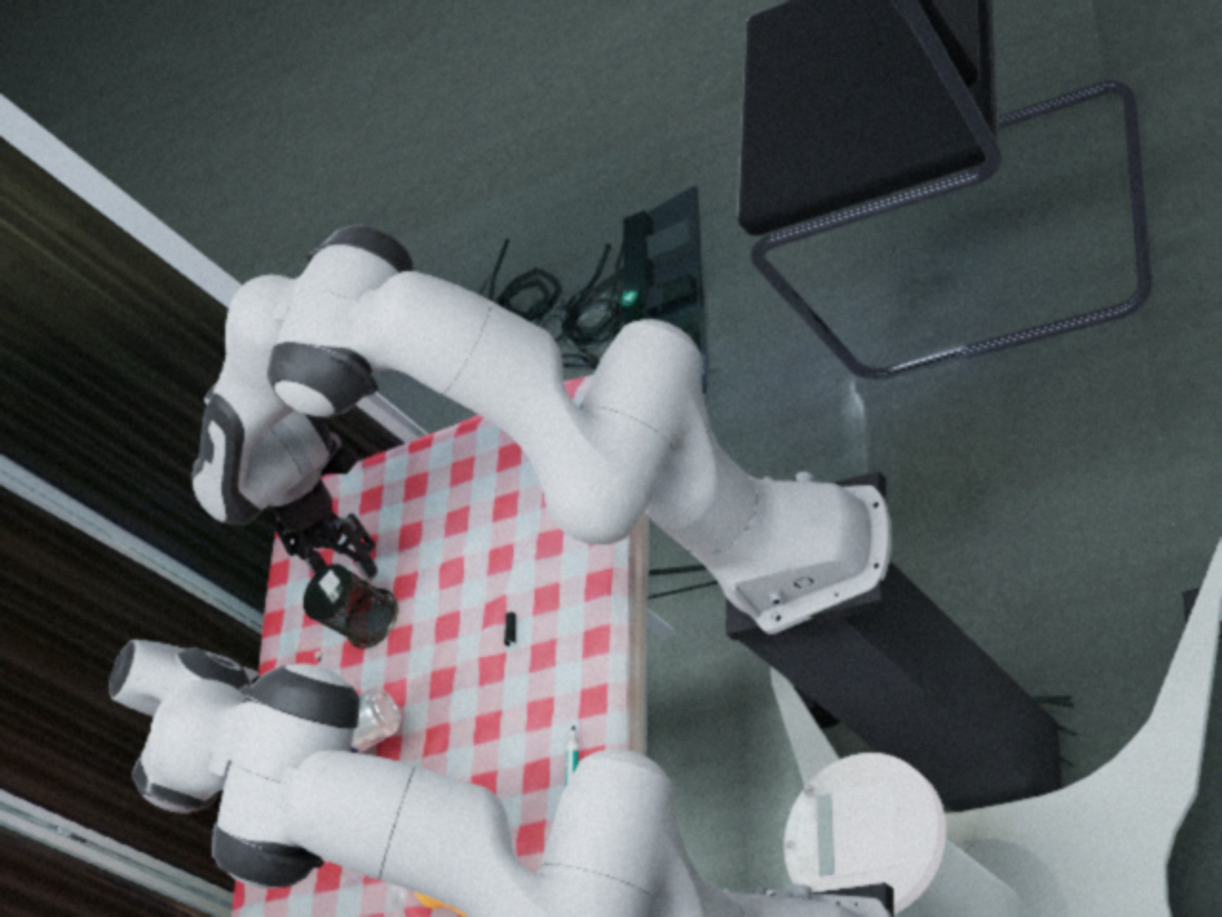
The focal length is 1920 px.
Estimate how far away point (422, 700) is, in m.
2.518
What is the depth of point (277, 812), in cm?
181.5
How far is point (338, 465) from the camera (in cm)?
253.9
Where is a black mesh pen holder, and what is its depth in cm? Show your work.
Location: (354, 619)
Edges: (307, 583), (391, 629)
Span in pixels = √((391 − 307)² + (629 − 583)²) = 96 px
Physical span ≈ 12.9 cm
Depth = focal length × physical span ÷ span in pixels = 1920 × 12.9 ÷ 96 = 258.0 cm
